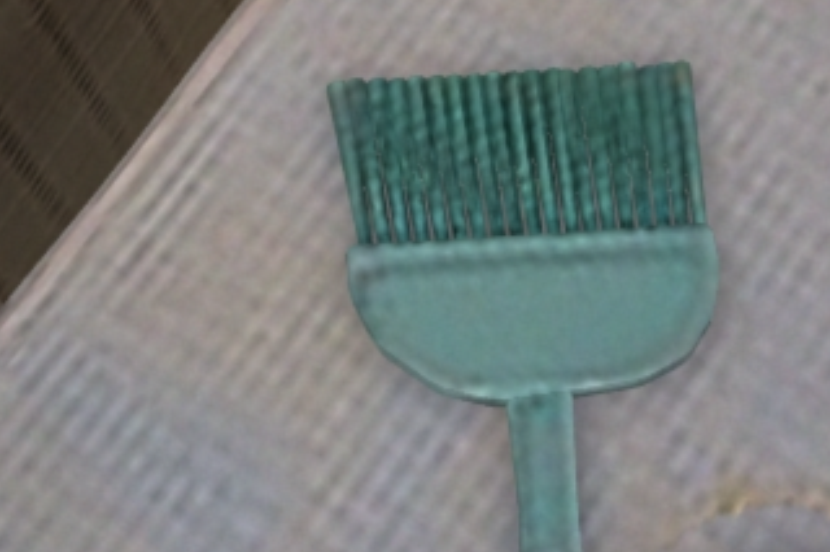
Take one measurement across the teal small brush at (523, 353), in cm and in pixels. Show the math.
Actual size ~ 9.9 cm
Opposite edges: (397, 367), (705, 334)
Size in pixels = sqrt((705 - 397)**2 + (367 - 334)**2) = 310 px
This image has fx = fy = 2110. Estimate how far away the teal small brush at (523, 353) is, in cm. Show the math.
Distance from the camera = focal length * actual size / size in pixels = 2110 * 9.9 / 310 = 67.4 cm
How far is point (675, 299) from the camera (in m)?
0.68
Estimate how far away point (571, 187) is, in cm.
69.8
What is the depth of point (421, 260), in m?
0.69
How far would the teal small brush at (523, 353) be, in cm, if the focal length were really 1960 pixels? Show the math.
Distance from the camera = focal length * actual size / size in pixels = 1960 * 9.9 / 310 = 62.6 cm
